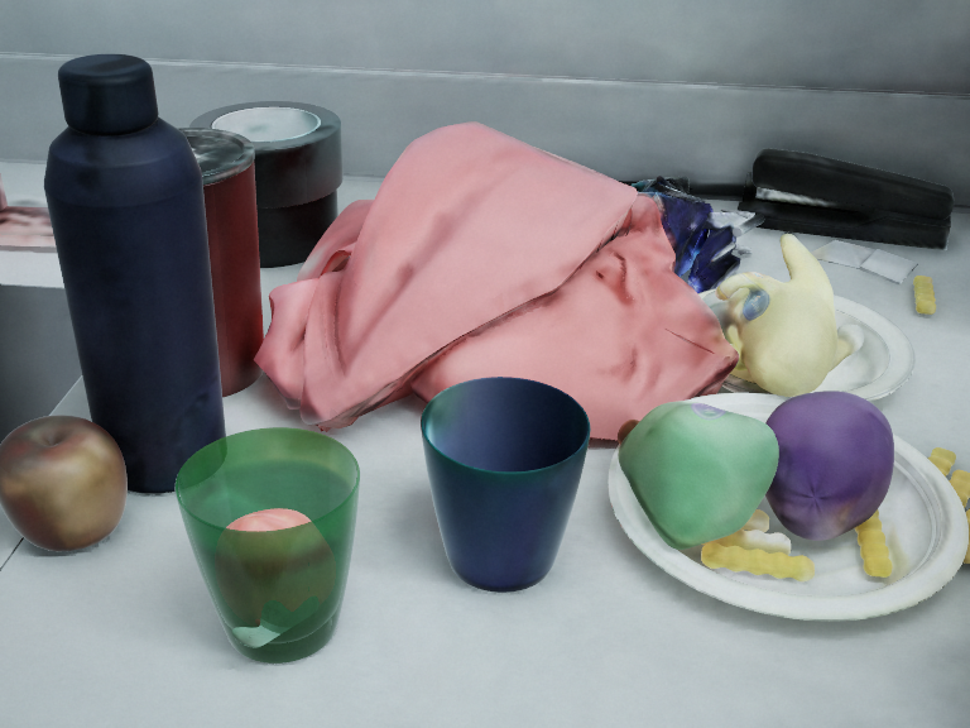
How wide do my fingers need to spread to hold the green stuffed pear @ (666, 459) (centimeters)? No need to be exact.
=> 7 cm
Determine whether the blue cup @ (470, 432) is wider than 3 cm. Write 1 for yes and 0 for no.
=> 1
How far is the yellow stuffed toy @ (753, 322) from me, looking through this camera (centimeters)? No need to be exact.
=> 67 cm
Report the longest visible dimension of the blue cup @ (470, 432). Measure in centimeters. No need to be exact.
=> 10 cm
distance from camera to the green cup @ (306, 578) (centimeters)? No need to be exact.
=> 47 cm
